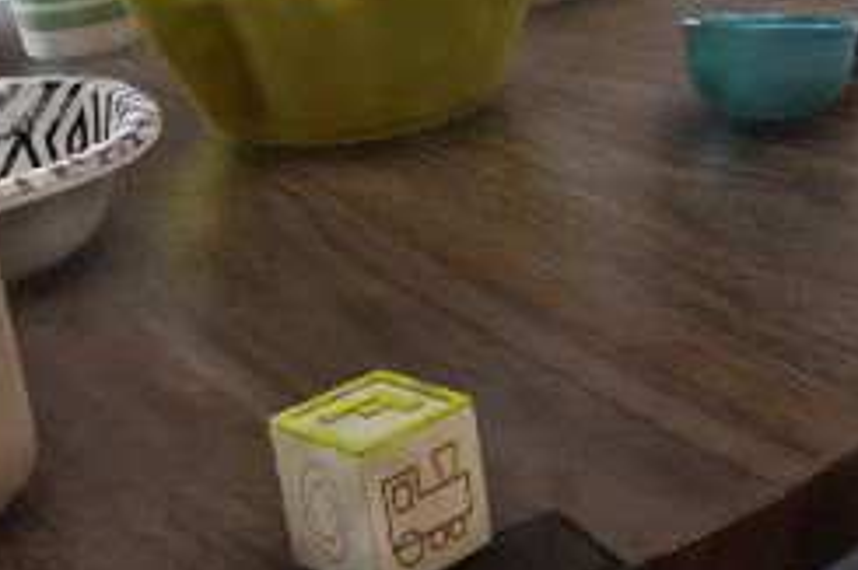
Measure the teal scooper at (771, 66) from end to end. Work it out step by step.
Real size ≈ 5.6 cm
Opposite edges: (686, 66), (850, 66)
Size in the image = 850 − 686 = 164 px
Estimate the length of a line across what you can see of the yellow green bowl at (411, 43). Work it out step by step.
Real size ≈ 13.6 cm
Opposite edges: (161, 60), (525, 13)
Size in the image = √((525 − 161)² + (60 − 13)²) = 367 px
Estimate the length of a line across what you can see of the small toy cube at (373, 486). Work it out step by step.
Real size ≈ 3.9 cm
Opposite edges: (284, 503), (479, 468)
Size in the image = √((479 − 284)² + (503 − 468)²) = 198 px
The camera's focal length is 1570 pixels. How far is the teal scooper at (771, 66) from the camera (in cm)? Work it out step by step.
Distance from the camera = focal length × real size ÷ size in the image = 1570 × 5.6 ÷ 164 = 53.6 cm
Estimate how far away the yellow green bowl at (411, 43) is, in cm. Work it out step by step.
Distance from the camera = focal length × real size ÷ size in the image = 1570 × 13.6 ÷ 367 = 58.2 cm
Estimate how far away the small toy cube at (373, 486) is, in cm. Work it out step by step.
Distance from the camera = focal length × real size ÷ size in the image = 1570 × 3.9 ÷ 198 = 30.9 cm
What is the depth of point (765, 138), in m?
0.54
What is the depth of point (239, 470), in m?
0.35
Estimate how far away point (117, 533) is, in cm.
33.0
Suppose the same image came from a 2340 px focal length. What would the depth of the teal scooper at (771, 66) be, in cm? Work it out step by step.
Distance from the camera = focal length × real size ÷ size in the image = 2340 × 5.6 ÷ 164 = 79.9 cm
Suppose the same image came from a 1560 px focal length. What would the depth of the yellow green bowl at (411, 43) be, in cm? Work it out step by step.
Distance from the camera = focal length × real size ÷ size in the image = 1560 × 13.6 ÷ 367 = 57.8 cm
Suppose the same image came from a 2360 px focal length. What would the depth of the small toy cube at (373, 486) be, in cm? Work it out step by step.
Distance from the camera = focal length × real size ÷ size in the image = 2360 × 3.9 ÷ 198 = 46.5 cm
